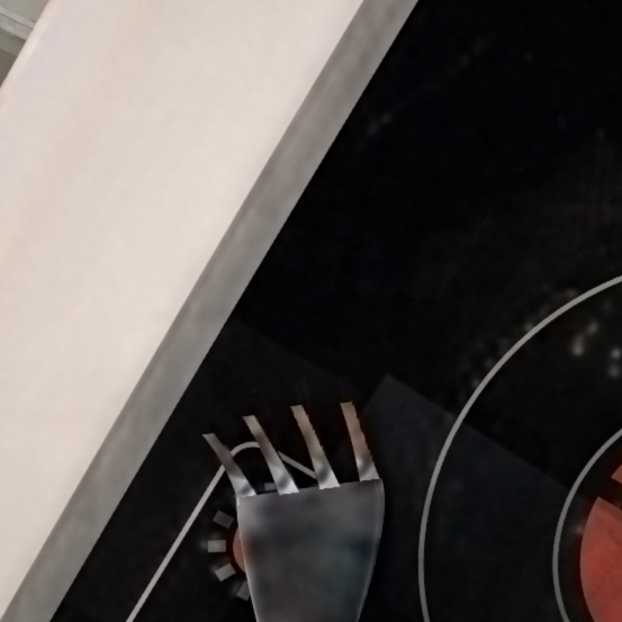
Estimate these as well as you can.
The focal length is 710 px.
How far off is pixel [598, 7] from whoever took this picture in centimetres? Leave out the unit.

11.1

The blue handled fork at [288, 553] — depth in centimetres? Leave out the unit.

12.3

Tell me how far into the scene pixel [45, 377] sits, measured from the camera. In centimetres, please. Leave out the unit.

12.7

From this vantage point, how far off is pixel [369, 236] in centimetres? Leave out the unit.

11.8

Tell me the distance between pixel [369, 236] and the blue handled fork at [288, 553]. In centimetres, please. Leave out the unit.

5.6

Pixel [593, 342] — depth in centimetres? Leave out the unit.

12.0

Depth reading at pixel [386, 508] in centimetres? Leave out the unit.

12.6

